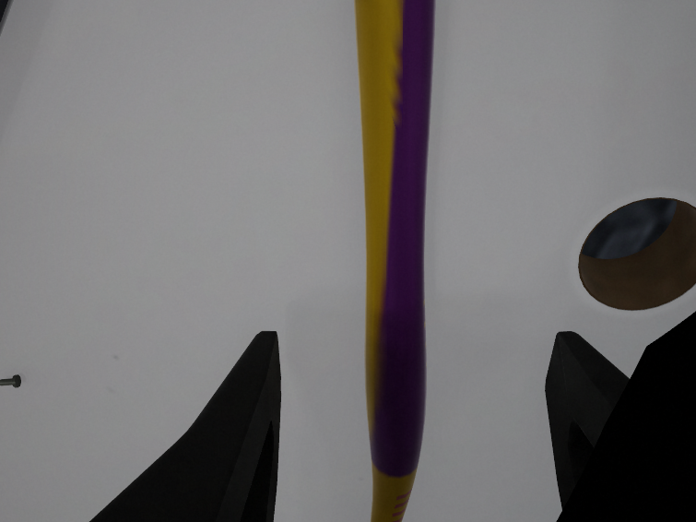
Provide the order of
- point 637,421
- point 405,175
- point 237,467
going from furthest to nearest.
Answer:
point 405,175 → point 237,467 → point 637,421

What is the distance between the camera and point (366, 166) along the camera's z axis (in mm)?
114

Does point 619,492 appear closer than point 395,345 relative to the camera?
Yes

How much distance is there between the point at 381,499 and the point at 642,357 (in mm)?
142

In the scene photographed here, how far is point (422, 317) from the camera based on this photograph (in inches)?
5.09

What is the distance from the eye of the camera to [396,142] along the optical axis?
0.109 metres

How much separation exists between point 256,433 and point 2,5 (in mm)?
66

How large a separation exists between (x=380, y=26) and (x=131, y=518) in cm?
6.6

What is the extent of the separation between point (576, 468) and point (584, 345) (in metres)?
0.019

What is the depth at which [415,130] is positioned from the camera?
10.8 cm

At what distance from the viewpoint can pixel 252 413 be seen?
100mm

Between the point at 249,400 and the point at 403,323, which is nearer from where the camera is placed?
the point at 249,400

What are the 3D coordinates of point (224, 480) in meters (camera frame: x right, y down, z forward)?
(-0.014, 0.024, 0.086)

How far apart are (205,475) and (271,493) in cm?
3.7

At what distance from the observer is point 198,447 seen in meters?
0.092

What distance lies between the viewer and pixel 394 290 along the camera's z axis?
0.405 feet

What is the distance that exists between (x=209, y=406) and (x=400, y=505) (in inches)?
2.56

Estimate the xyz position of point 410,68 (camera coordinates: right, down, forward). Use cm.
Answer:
(0.8, -2.6, 10.3)

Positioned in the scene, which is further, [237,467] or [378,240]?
[378,240]

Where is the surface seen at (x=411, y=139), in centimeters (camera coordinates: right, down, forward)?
(0.9, -1.7, 10.9)

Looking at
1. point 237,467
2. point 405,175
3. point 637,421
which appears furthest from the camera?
point 405,175

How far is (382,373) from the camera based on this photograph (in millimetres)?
132

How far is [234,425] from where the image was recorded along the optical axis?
0.097 m
